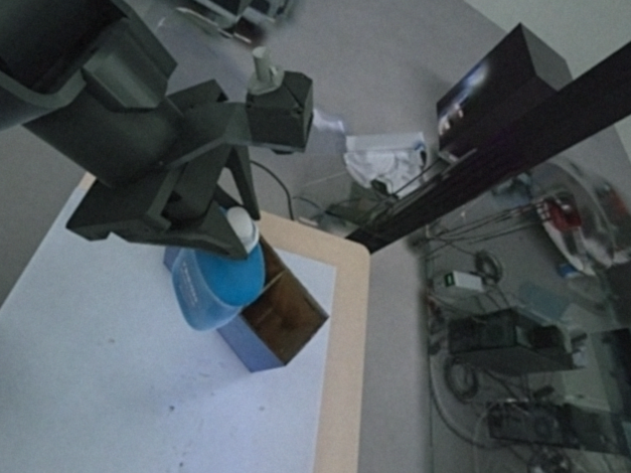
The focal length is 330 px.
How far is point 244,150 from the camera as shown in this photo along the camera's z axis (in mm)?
218

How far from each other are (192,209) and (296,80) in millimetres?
84

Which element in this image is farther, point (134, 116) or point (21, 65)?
point (134, 116)

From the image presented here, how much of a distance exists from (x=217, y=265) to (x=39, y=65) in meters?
0.16

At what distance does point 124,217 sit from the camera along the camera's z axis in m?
0.16

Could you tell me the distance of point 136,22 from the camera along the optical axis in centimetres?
15.5

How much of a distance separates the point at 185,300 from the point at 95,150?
0.770ft

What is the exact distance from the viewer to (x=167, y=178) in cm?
16.0

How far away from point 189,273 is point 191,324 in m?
0.08

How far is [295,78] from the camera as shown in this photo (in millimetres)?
141

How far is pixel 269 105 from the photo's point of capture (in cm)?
13.2

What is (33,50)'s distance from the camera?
12.3 cm

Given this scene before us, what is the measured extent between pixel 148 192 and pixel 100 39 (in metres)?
0.07

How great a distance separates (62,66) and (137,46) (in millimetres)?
34

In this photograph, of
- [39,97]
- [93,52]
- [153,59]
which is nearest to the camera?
[39,97]

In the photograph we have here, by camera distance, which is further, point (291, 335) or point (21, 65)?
point (291, 335)

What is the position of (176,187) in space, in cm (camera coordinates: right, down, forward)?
(-7.0, -2.4, 16.4)

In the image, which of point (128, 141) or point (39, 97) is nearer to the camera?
point (39, 97)

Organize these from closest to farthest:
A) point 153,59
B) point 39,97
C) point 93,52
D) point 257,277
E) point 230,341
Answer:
point 39,97 < point 93,52 < point 153,59 < point 257,277 < point 230,341

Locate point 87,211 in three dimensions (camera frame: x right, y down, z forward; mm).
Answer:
(-120, -13, 176)

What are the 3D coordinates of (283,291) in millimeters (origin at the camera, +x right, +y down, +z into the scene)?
(-56, 90, 547)

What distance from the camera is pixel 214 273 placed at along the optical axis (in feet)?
0.85

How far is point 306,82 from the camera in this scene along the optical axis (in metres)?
0.14
